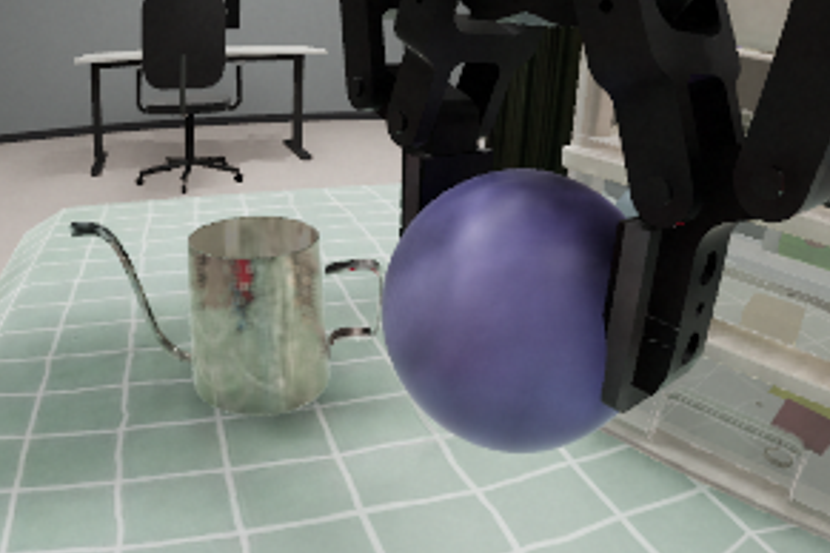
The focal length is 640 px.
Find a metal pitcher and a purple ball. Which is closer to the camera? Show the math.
Metal pitcher: at (263, 352), depth ≈ 27.6 cm
Purple ball: at (477, 275), depth ≈ 11.4 cm
Depths: 11.4 < 27.6
Closer to the camera: purple ball
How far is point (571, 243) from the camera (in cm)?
11.5
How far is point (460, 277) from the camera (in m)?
0.116
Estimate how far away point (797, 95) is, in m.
0.077
